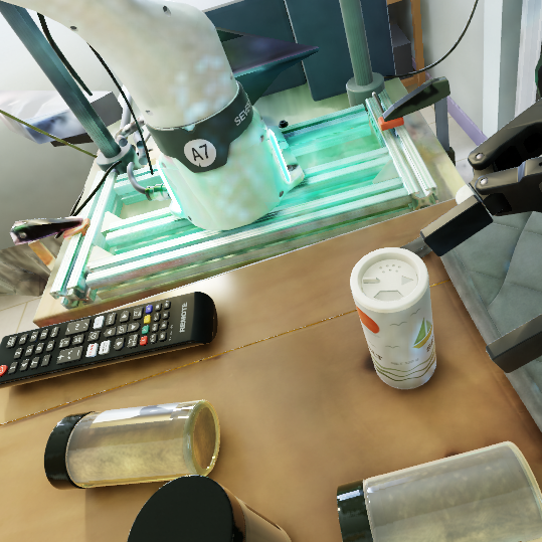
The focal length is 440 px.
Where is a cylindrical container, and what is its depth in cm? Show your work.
Pixel: (457, 531)
Endpoints: (372, 532), (538, 487)
Span in pixels = √((538 - 372)² + (532 - 487)²) = 172 px
Physical span ≈ 7.7 cm
Depth = focal length · physical span / span in pixels = 440 · 7.7 / 172 = 19.7 cm
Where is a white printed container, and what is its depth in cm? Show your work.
Pixel: (410, 350)
Endpoints: (361, 322), (432, 314)
Span in pixels = √((432 - 361)² + (322 - 314)²) = 71 px
Physical span ≈ 3.9 cm
Depth = focal length · physical span / span in pixels = 440 · 3.9 / 71 = 24.2 cm
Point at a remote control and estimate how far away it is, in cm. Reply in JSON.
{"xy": [59, 344], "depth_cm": 33.8}
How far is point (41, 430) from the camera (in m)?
0.319
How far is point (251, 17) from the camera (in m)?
0.773
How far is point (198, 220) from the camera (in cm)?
56.5
